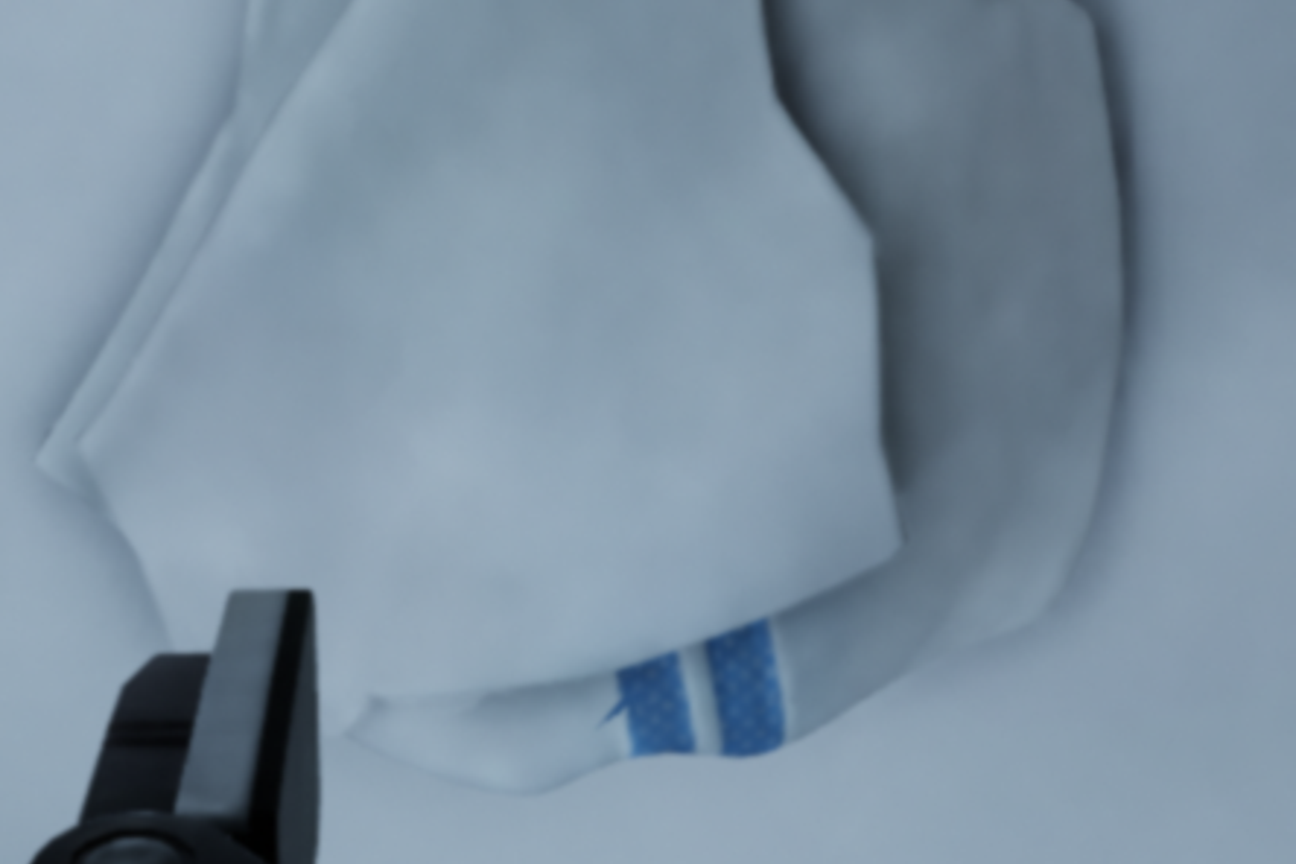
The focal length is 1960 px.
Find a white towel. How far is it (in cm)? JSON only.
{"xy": [696, 237], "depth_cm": 25.9}
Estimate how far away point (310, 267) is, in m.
0.296
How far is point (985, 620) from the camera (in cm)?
31.5
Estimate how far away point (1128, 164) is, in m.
0.325
